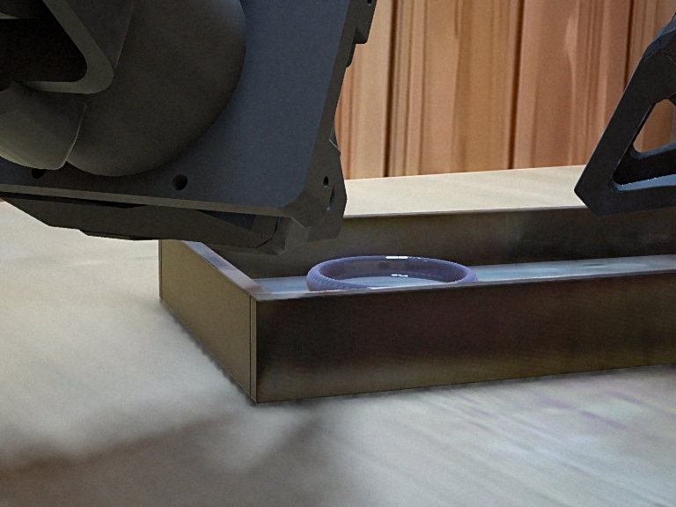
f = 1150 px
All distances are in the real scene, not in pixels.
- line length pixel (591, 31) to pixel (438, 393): 726 mm
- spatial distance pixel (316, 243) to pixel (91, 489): 230 mm
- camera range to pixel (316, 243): 492 mm
